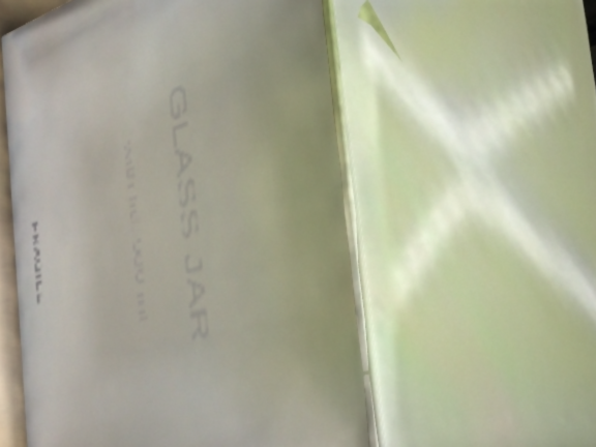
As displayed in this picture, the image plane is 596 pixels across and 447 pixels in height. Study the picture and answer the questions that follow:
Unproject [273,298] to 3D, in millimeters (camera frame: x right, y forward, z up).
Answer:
(-6, 440, -20)

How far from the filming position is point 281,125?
1.451 ft

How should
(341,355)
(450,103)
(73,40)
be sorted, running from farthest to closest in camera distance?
(73,40) → (450,103) → (341,355)

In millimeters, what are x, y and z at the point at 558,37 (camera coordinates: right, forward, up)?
(78, 497, 55)

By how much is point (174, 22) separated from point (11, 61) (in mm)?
84

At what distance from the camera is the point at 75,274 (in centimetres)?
50.7

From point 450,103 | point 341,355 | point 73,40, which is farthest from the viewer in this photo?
point 73,40

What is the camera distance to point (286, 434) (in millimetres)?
434

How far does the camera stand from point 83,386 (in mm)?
500

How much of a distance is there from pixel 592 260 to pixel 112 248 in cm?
14.1

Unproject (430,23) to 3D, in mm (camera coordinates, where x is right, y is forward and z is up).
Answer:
(37, 457, 55)

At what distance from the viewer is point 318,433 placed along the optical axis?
16.73 inches

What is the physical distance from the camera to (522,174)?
1.542 feet

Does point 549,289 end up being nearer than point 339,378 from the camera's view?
No

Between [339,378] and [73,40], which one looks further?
[73,40]

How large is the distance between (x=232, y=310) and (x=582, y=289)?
0.10 meters

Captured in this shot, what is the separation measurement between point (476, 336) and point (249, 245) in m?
0.07

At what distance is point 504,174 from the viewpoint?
465 millimetres

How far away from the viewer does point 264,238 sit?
0.45 meters

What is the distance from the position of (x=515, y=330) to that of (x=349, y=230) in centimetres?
6.3

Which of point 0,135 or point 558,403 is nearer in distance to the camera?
point 558,403

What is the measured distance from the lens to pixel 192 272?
18.33 inches
